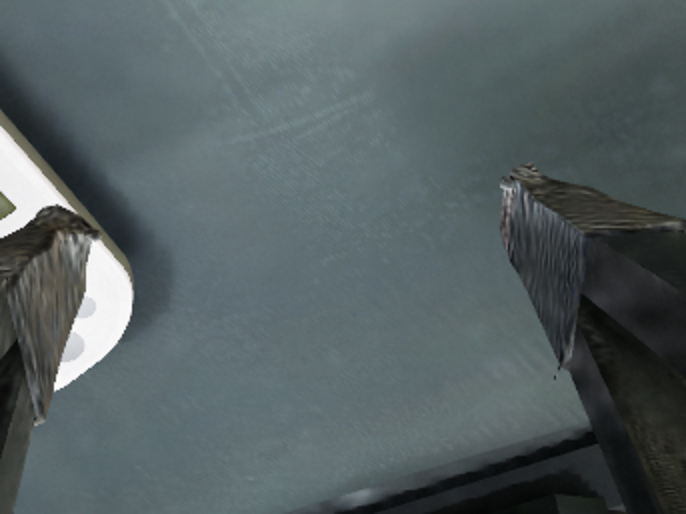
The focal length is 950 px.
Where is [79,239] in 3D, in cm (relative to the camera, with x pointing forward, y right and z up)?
(14.2, -4.0, 0.3)

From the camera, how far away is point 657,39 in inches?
10.40

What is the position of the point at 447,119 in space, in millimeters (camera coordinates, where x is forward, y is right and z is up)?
(280, 30, 40)

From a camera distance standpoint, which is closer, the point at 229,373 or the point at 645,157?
the point at 645,157

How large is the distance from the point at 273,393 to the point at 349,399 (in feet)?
0.098

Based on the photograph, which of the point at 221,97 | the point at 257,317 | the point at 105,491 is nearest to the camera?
the point at 221,97

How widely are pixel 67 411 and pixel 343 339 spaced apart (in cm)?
11.7

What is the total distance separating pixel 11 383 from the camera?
0.410 ft

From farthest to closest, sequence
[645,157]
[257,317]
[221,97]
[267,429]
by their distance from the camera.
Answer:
[267,429] → [257,317] → [645,157] → [221,97]

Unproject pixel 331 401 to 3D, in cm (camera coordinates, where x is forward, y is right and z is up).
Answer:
(37.6, -0.5, -5.7)

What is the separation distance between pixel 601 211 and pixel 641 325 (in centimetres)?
2.2

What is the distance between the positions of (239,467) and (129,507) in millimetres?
60

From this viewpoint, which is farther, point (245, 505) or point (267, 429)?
point (245, 505)

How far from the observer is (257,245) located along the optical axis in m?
0.313

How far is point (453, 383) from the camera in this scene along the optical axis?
0.370 meters

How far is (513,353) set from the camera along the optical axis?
359 mm

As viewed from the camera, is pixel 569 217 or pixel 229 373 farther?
pixel 229 373

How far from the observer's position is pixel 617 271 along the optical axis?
11.9 cm

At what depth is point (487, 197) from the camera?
303 millimetres

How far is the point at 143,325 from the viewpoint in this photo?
339 millimetres

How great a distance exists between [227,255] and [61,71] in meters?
0.085

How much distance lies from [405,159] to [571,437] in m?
0.169

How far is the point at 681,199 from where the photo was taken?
307 mm
